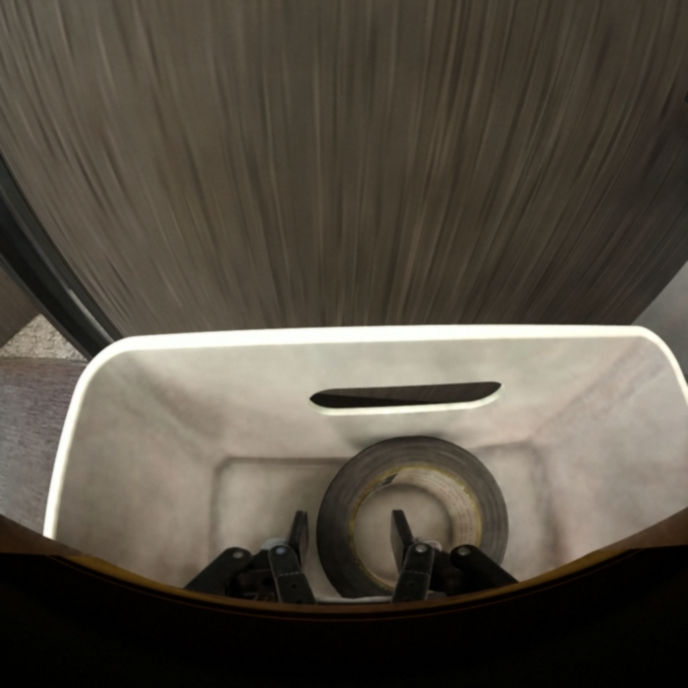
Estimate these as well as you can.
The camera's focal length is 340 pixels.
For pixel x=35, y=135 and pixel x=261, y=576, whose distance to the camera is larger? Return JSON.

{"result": "pixel x=35, y=135"}

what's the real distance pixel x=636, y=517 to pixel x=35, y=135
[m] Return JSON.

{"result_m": 0.634}

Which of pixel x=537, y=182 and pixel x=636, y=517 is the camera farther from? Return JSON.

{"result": "pixel x=537, y=182"}

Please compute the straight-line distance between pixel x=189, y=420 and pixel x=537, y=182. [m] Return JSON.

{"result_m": 0.353}

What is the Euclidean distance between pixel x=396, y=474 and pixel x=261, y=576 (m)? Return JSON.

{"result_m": 0.110}

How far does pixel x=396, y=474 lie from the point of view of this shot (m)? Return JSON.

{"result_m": 0.202}

